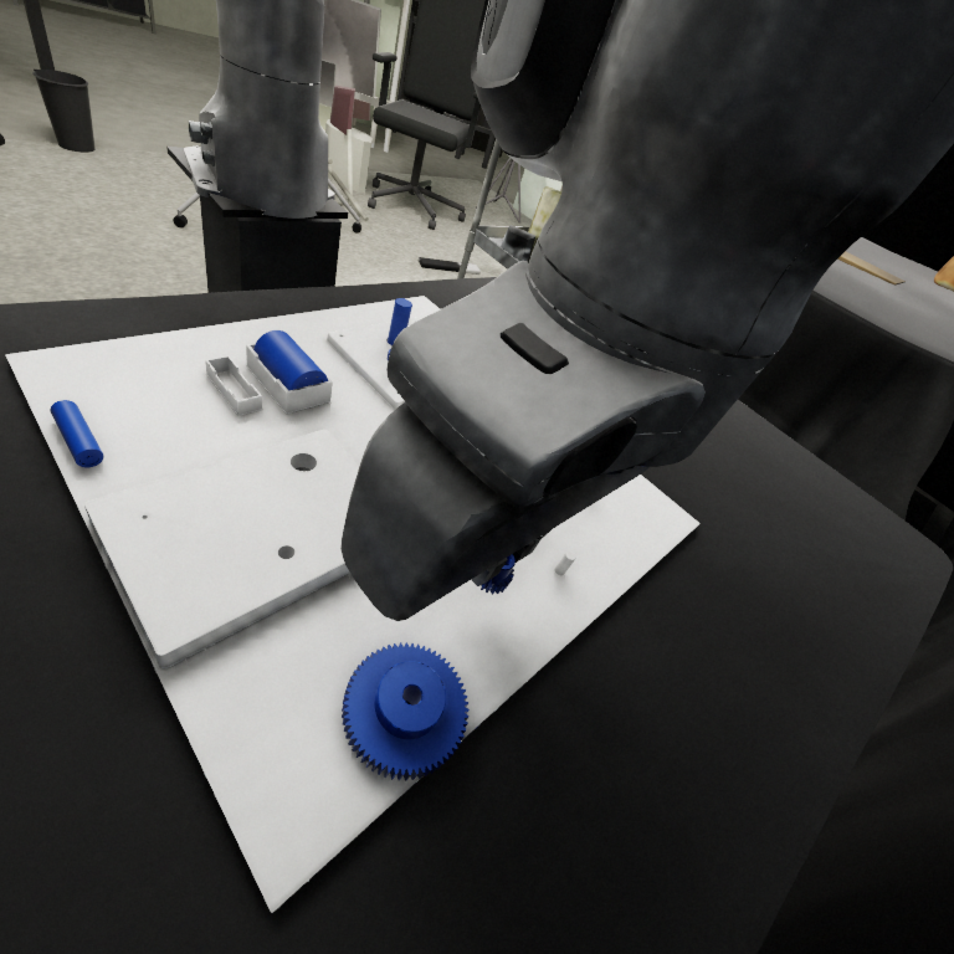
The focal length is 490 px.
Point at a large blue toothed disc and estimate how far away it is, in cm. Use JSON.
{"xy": [411, 743], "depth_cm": 23.1}
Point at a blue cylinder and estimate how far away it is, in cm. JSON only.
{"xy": [83, 449], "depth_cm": 29.0}
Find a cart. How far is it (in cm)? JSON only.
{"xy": [480, 236], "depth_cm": 165.1}
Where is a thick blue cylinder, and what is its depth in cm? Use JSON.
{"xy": [296, 360], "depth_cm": 37.1}
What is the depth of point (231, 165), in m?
0.594
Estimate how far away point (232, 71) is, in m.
0.542
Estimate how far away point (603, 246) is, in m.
0.136
